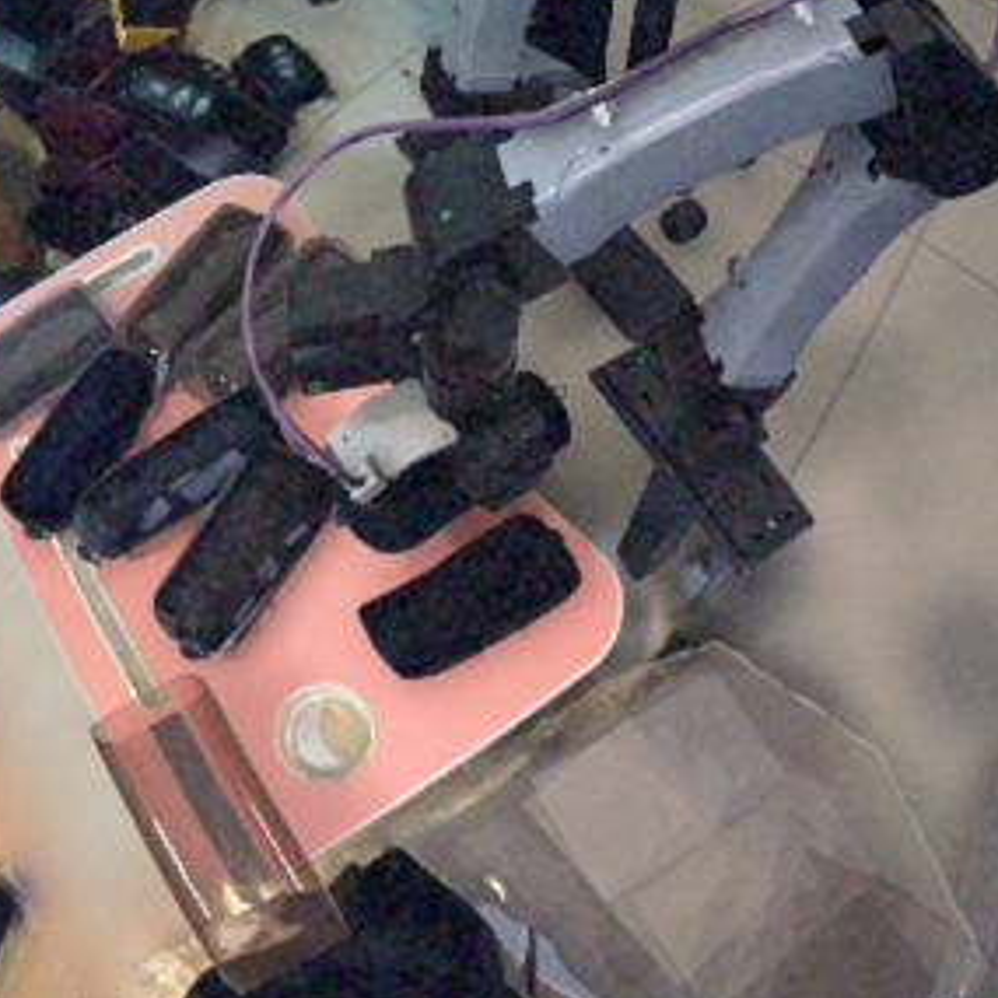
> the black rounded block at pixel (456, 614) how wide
6.9 cm
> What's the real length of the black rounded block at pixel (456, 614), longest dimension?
15.3 cm
